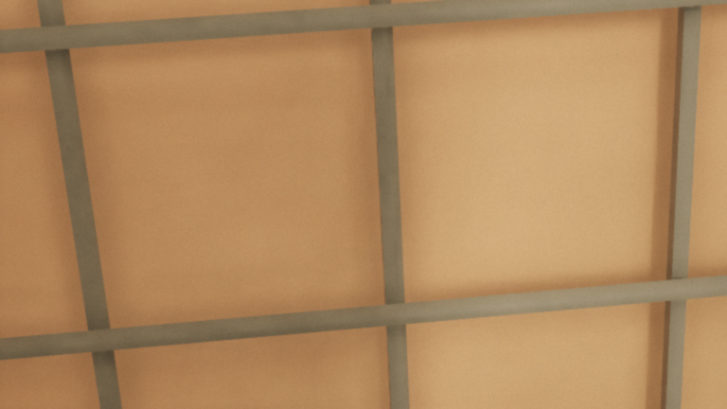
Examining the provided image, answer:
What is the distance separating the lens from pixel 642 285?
0.09 meters

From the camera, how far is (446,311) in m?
0.09

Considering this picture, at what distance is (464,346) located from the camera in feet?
0.33

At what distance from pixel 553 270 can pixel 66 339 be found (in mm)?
54

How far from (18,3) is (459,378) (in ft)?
0.21

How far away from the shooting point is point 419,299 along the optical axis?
0.10 metres

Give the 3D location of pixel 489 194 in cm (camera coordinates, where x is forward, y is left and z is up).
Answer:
(9.6, -1.4, 0.1)

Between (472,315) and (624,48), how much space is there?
0.109 feet

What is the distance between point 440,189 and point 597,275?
0.070 feet

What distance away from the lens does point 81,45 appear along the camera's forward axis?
82mm

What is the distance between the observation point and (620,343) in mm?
102

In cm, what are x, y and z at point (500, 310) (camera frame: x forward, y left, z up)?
(9.2, -1.5, -1.1)

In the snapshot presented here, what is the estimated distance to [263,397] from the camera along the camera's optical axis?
0.10 metres

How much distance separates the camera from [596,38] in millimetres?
92

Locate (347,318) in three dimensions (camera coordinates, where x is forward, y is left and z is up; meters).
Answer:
(0.091, 0.002, -0.012)

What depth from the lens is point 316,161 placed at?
0.305ft

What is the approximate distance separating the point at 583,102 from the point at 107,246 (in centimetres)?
5.4

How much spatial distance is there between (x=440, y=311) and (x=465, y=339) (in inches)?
0.40
